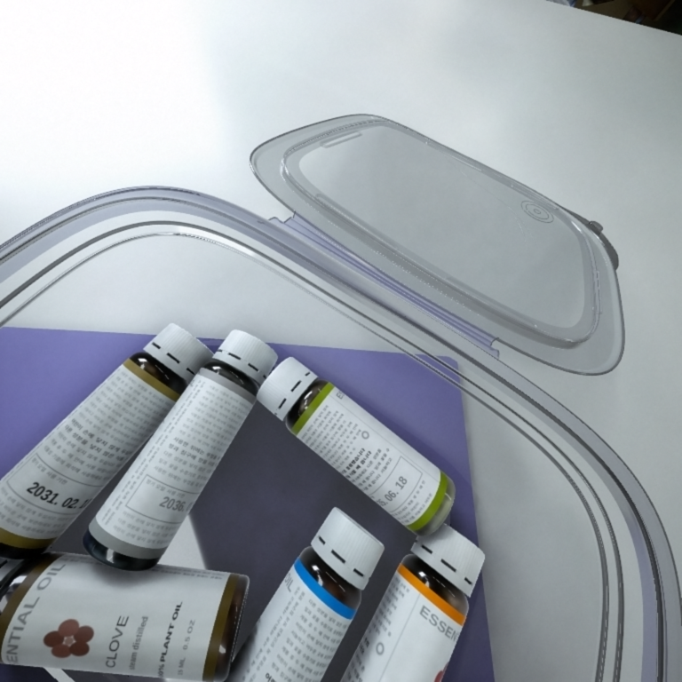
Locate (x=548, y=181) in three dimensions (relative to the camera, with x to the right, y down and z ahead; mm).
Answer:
(145, -111, 213)

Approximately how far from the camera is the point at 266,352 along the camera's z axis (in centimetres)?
11.6

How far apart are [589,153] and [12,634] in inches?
14.99

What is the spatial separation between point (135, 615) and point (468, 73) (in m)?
0.37

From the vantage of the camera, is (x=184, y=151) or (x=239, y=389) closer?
(x=239, y=389)

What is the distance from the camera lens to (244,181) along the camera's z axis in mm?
171

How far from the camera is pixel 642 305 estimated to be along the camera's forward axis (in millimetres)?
185

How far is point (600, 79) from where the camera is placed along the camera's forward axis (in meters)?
0.28

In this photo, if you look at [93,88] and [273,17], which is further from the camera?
[273,17]

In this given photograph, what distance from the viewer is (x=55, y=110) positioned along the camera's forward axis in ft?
0.55

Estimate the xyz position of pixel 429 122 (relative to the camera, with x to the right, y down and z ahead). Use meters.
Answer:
(0.062, -0.154, 0.215)

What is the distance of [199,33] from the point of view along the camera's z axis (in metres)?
0.21

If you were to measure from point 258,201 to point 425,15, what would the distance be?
259 millimetres

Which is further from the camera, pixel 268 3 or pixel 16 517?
pixel 268 3

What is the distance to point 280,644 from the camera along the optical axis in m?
0.08

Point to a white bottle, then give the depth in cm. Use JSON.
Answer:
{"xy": [108, 435], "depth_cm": 9.6}

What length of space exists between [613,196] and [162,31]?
1.090ft

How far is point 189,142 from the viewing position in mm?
174
